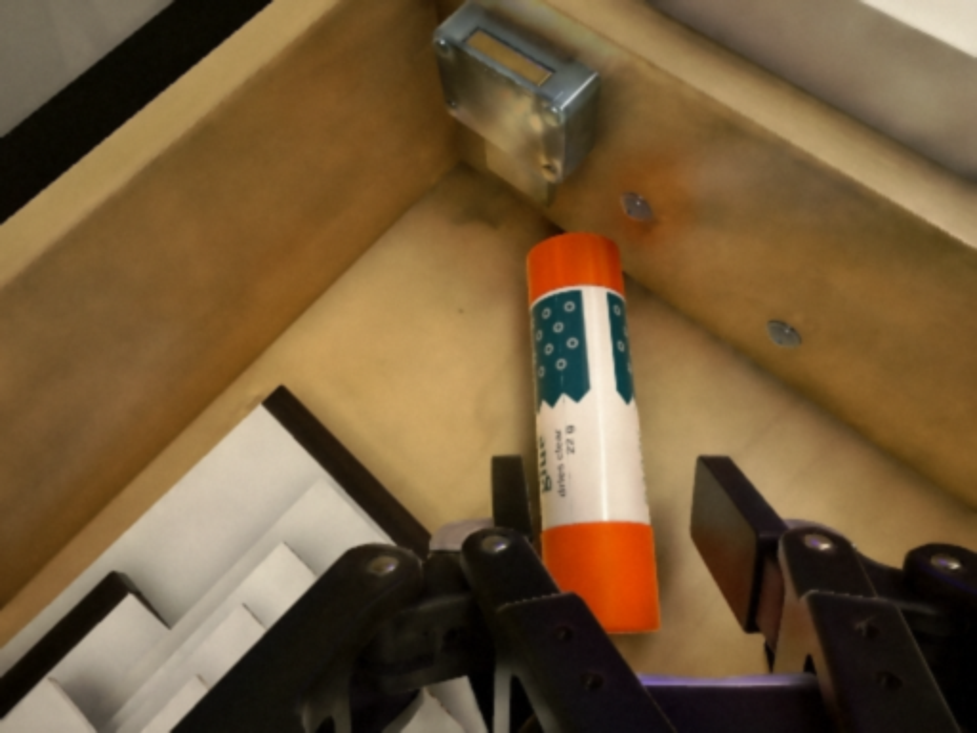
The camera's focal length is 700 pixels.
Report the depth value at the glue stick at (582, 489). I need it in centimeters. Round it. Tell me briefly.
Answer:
From where the picture was taken, the glue stick at (582, 489) is about 17 cm away.
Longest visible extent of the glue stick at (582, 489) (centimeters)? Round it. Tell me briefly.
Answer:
End to end, the glue stick at (582, 489) spans about 8 cm.
